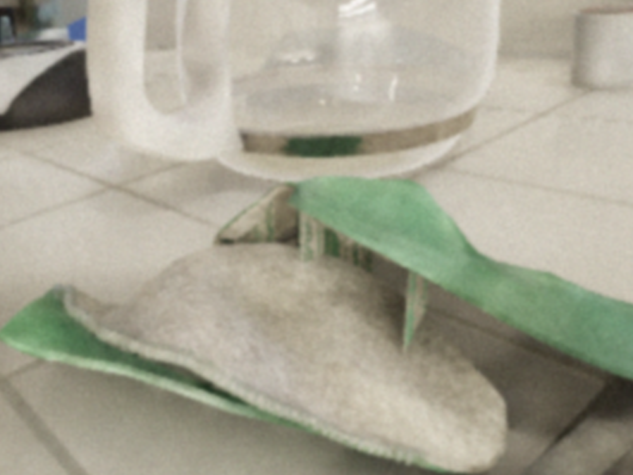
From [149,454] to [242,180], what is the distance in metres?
0.183

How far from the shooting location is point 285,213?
0.180 m

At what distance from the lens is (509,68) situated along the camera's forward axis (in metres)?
0.506

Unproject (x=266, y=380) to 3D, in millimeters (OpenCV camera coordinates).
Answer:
(-12, 29, 121)

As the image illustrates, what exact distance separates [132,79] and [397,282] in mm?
123

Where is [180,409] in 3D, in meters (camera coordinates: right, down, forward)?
(-0.036, 0.044, 0.143)

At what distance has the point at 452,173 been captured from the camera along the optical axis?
29.7cm

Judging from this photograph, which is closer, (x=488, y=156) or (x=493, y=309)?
(x=493, y=309)

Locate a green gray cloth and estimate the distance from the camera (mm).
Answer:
(407, 390), 136 mm

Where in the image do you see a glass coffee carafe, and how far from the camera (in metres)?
(295, 53), 0.238 metres

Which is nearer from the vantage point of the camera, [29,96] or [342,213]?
[342,213]

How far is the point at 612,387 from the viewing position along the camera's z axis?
16.3cm

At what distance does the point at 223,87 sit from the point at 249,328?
0.491ft

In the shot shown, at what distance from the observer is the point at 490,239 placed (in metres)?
0.233

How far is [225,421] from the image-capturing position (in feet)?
0.462

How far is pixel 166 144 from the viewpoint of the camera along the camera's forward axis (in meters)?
0.236

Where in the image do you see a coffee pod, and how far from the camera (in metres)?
[615,41], 0.412 metres

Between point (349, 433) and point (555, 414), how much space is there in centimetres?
5.4

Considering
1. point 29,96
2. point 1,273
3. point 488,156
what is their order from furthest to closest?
point 29,96 > point 488,156 > point 1,273

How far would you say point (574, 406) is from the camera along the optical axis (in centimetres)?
15.5
